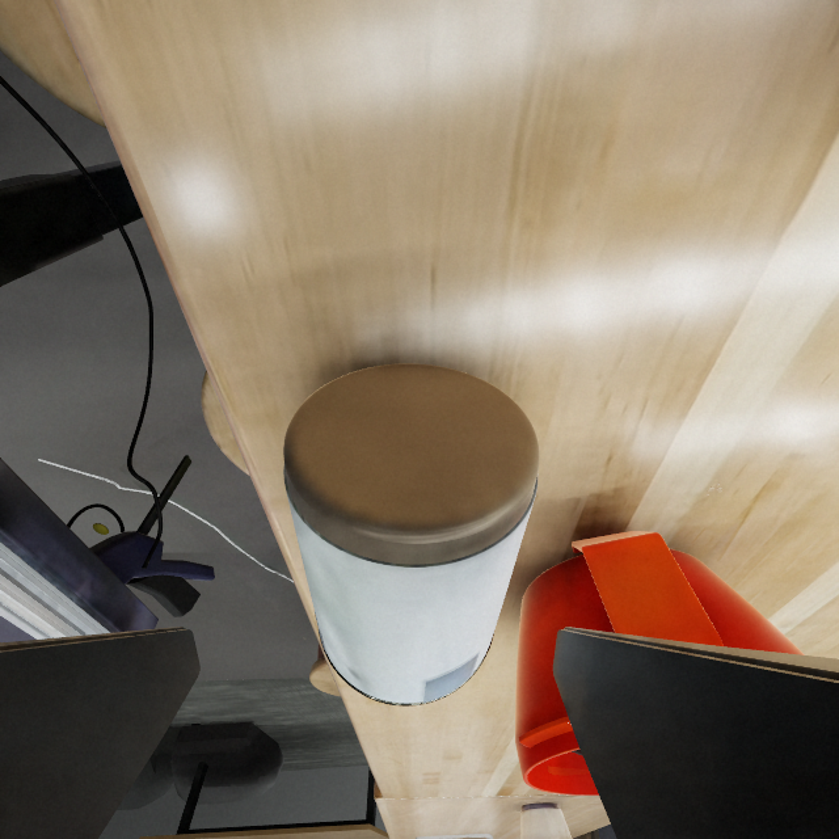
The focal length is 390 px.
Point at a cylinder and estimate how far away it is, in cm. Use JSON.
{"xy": [382, 540], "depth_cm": 8.0}
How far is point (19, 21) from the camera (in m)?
0.302
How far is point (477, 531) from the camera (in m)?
0.082
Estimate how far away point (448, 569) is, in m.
0.085
